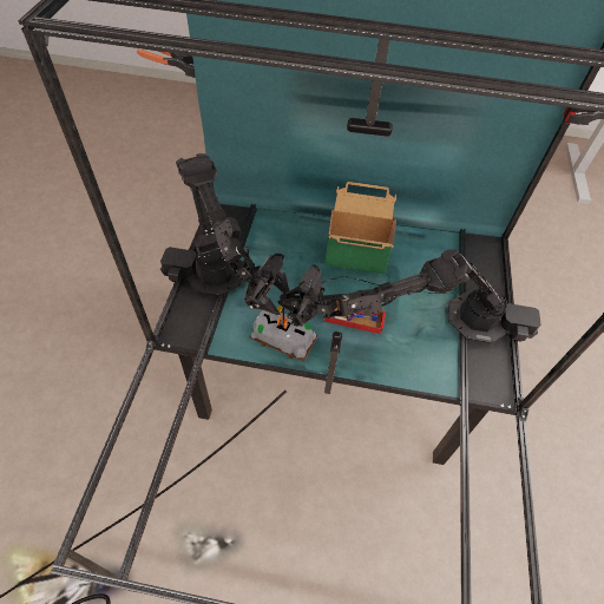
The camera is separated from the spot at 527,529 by 1.32 meters.
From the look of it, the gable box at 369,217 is 1.80 meters from the camera.
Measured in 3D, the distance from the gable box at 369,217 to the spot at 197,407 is 1.09 meters.
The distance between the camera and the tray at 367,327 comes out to 1.67 meters.
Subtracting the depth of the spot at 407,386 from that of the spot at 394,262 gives 0.31 meters.
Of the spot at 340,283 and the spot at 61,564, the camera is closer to the spot at 61,564.
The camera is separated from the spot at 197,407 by 2.15 meters.
